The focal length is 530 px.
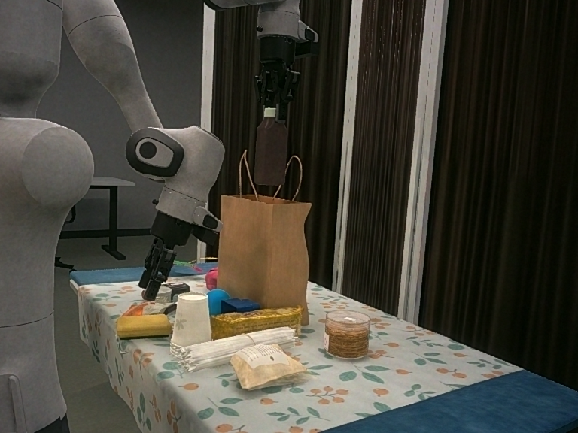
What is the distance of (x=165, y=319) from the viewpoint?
1045 mm

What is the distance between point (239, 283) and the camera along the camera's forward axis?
1.15 meters

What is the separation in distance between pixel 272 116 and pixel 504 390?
674mm

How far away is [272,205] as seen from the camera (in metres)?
1.05

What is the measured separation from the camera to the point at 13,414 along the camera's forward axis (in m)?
0.63

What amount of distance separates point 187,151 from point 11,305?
45.5 cm

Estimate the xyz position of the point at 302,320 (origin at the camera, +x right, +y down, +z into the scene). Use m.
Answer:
(0.030, 0.223, 1.132)

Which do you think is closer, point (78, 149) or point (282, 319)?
point (78, 149)

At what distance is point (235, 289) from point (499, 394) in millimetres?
568

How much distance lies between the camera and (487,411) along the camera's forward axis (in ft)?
2.59

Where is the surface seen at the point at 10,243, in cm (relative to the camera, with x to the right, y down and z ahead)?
(-32.2, 3.2, 61.1)

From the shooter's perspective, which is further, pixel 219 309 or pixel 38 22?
pixel 219 309

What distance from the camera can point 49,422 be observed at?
0.67 m

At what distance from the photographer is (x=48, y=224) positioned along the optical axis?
62.3 cm

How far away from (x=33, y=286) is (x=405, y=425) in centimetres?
52.4

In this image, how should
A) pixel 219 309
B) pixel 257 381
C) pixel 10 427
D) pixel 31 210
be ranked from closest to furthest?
pixel 31 210
pixel 10 427
pixel 257 381
pixel 219 309

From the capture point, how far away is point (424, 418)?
0.76 m
